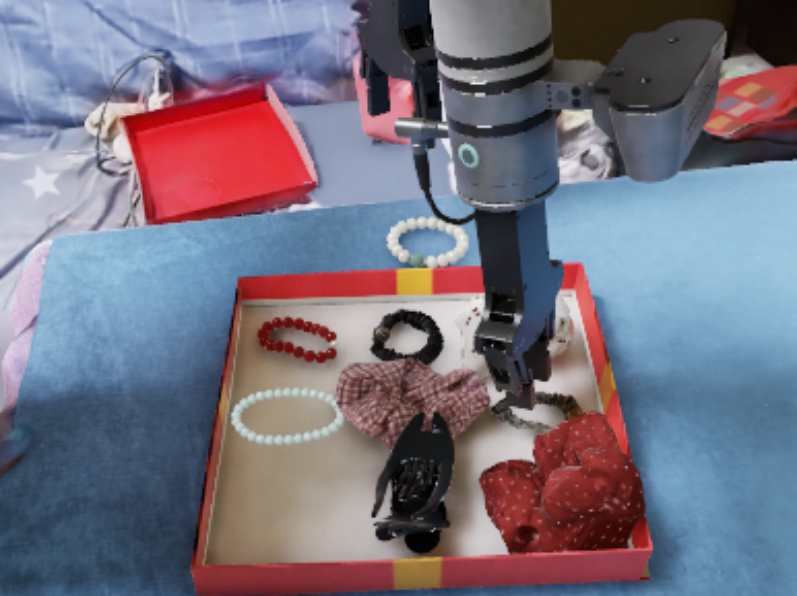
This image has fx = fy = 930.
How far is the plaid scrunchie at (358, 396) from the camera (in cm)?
62.6
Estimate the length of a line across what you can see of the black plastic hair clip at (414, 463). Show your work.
True span ~ 8.9 cm
Edge pixels: (408, 548), (418, 412)
Apparent span = sqrt((418 - 408)**2 + (548 - 412)**2) = 136 px
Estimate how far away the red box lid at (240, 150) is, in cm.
142.8
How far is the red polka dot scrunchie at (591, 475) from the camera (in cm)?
53.9
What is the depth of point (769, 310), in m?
0.728
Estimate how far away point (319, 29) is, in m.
1.583
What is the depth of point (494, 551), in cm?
55.8
